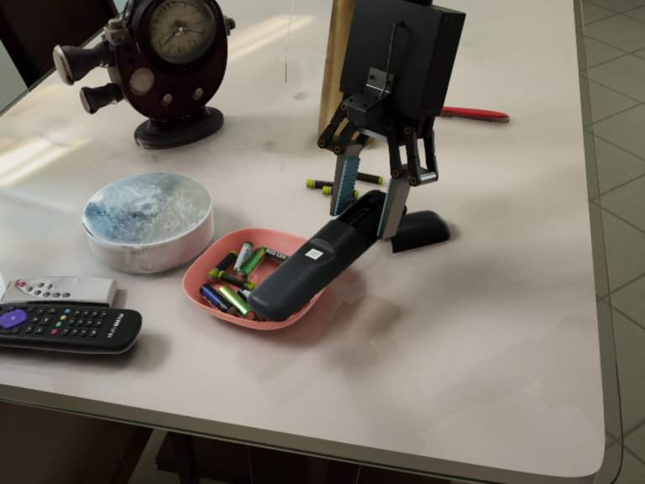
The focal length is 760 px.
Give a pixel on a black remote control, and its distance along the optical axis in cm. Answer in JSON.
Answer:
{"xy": [353, 234], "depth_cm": 72.2}

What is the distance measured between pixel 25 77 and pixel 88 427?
65.2cm

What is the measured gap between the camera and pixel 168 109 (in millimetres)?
995

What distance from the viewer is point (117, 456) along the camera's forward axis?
41.03 inches

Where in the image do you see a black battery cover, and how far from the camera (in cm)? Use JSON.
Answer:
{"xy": [424, 234], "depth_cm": 83.2}

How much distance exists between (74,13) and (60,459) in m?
0.93

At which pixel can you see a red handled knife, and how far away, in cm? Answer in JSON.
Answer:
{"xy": [505, 118], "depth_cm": 104.7}

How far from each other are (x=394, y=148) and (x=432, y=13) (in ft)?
0.40

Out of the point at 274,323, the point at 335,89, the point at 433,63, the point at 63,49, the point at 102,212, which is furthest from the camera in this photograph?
the point at 335,89

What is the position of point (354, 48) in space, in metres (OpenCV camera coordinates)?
(0.030, -0.178, 0.700)

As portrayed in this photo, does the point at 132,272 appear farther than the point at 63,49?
No

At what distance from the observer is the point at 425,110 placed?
67.5 cm

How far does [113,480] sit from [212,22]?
62.8 cm

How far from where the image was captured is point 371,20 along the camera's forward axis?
26.86 inches

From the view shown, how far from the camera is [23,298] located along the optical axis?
0.76 m

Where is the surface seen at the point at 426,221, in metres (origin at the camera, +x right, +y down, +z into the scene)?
(0.114, -0.023, 0.840)

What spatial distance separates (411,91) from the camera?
2.198 feet

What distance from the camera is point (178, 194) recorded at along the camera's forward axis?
0.85 m

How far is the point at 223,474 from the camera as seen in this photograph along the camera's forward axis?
153.5cm

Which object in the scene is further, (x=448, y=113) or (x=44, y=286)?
(x=448, y=113)
